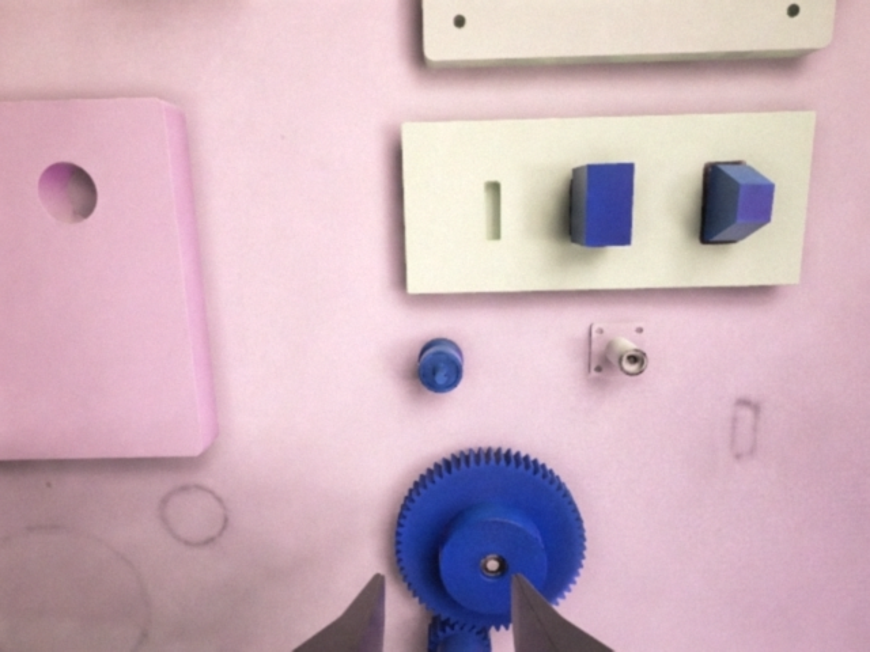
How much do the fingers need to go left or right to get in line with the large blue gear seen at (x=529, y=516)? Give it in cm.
Around 2.7 centimeters right.
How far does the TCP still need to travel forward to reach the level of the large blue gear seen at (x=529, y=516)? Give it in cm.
Approximately 3.4 centimeters.
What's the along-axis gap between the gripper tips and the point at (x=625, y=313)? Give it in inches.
Approx. 1.0 inches.
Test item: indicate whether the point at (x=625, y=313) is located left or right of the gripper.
Going by the photo, right.
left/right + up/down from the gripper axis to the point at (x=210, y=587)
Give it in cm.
Move the gripper 8.3 centimeters left and 1.7 centimeters down.
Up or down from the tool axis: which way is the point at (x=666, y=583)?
In the gripper's frame, pointing straight at the point at (x=666, y=583) requires the gripper to move down.
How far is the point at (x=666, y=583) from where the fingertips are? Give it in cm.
Distance is 9.4 centimeters.
